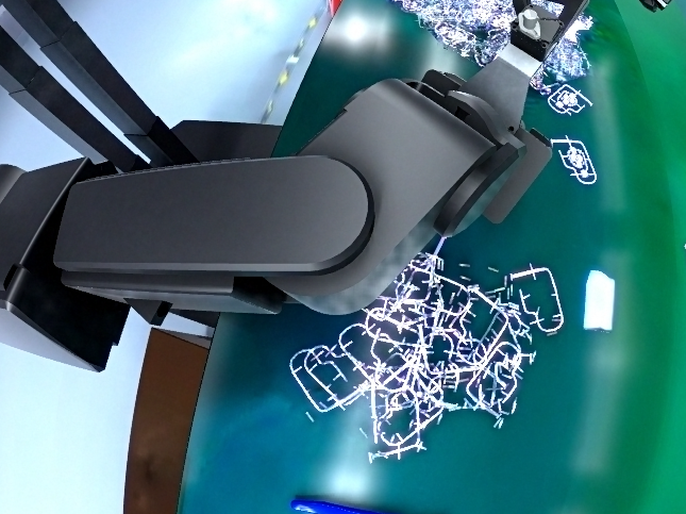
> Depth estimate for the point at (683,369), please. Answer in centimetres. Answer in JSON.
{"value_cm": 21.5}
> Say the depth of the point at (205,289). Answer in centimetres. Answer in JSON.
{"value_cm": 12.5}
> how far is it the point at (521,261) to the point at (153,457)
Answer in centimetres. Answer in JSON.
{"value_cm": 83.2}
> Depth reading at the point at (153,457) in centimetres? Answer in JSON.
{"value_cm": 64.6}
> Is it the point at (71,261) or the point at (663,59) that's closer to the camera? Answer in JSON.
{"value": "point at (71,261)"}
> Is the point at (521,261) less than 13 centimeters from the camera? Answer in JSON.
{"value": false}
